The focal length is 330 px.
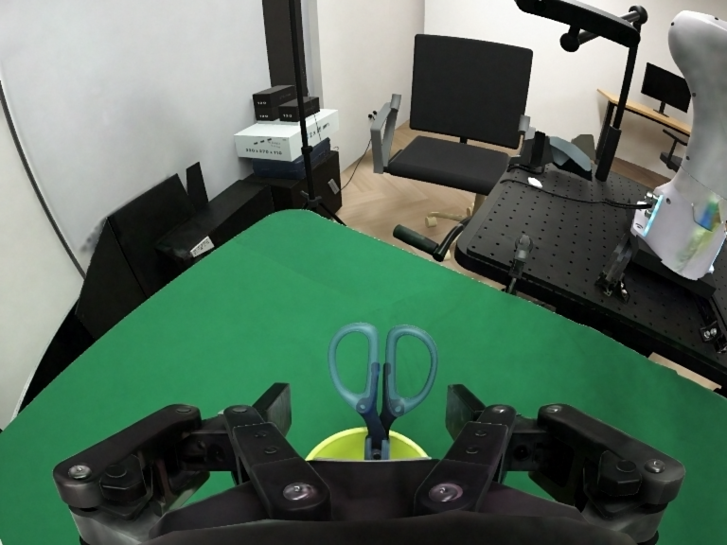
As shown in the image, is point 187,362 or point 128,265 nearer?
point 187,362

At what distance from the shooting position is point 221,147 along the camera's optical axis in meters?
1.330

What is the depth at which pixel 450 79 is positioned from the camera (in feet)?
4.524

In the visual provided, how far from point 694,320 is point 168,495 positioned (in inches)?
25.41

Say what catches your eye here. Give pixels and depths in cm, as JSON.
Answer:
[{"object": "blue scissors", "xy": [392, 399], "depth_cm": 18.3}]

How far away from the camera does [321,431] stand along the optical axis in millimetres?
281

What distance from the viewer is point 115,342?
350 millimetres

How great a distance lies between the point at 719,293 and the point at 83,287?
1.419 m

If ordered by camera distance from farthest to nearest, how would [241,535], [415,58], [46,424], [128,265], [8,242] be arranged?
[415,58] → [128,265] → [8,242] → [46,424] → [241,535]

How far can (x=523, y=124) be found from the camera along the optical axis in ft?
3.744

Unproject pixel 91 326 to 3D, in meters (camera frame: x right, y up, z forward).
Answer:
(-0.671, -0.134, 0.615)

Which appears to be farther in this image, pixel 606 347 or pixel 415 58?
pixel 415 58

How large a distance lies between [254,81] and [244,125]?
8.86 inches

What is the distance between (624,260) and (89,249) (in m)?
1.433

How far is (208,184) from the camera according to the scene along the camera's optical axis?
1333 mm

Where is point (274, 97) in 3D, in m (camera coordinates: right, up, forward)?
(-0.417, 0.813, 1.355)

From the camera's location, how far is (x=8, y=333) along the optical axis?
0.603 m

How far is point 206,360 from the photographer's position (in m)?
0.338
